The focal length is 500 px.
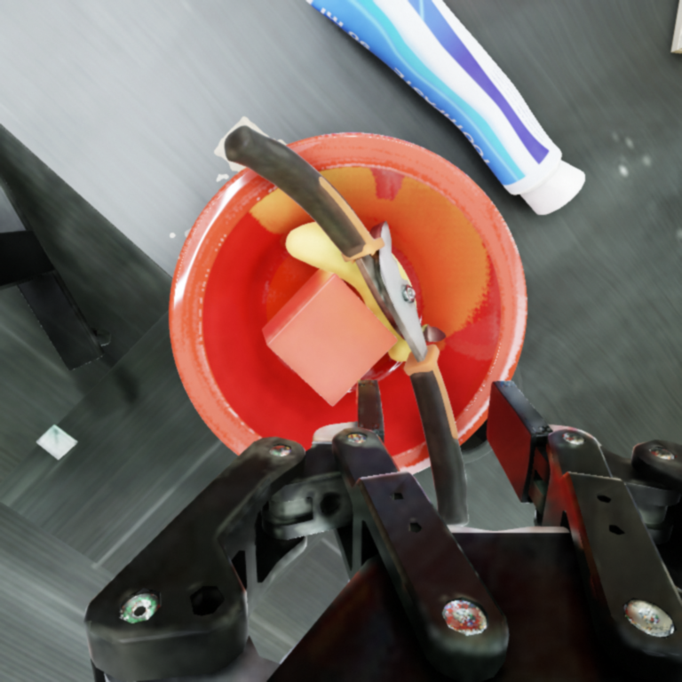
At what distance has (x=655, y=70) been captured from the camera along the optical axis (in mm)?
294

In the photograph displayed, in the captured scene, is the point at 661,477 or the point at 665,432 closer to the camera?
the point at 661,477

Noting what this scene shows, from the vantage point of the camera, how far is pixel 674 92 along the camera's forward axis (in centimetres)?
29.9

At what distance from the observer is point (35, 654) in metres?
1.086

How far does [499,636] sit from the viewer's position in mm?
66

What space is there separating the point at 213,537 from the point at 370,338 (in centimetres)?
16.6

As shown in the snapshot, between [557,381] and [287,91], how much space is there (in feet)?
0.788

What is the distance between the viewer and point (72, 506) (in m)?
1.026

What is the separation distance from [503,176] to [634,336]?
0.498 ft

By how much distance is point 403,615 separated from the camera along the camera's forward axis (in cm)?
7.7

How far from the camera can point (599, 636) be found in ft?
0.233

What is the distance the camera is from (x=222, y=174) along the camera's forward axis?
0.262 m

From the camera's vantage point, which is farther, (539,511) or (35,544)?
(35,544)

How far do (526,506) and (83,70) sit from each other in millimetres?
366

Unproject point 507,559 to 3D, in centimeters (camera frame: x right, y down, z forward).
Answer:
(2.9, 3.9, 8.9)

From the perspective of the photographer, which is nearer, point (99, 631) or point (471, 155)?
point (99, 631)

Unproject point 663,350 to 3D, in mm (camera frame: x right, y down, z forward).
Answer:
(218, 6, 341)
